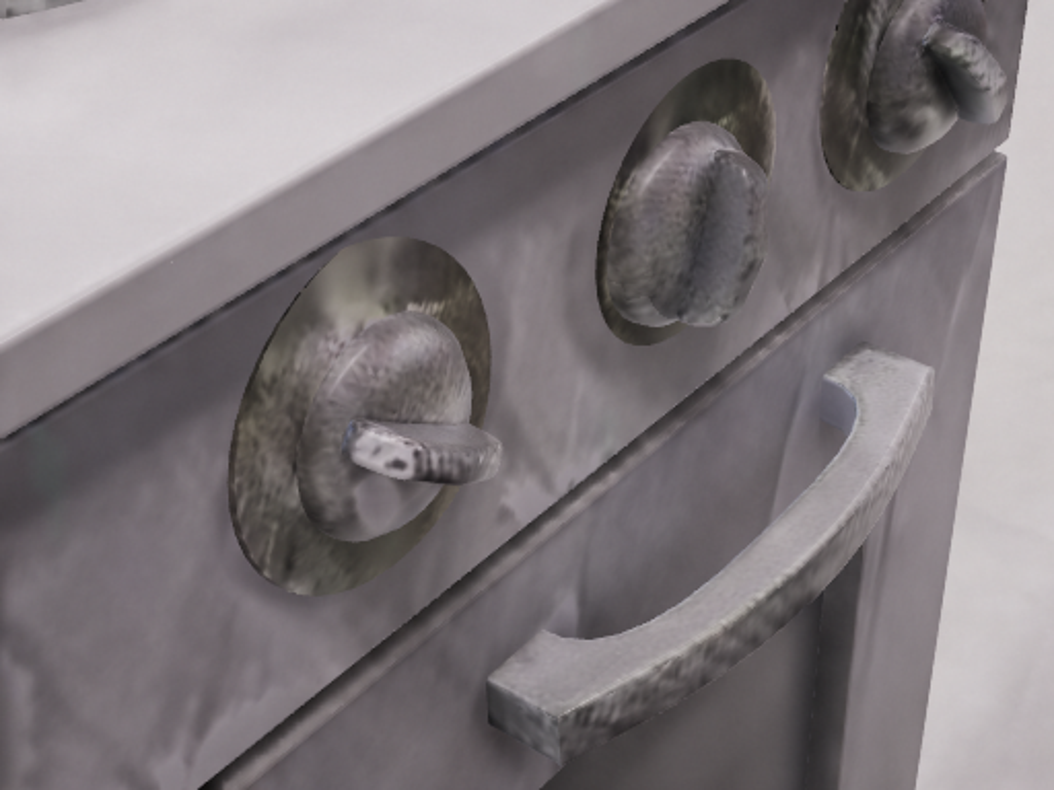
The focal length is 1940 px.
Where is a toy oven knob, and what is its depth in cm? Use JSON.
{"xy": [680, 256], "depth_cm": 31.7}
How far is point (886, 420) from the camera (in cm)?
38.3
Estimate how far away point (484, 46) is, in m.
0.269
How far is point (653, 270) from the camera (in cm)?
31.5
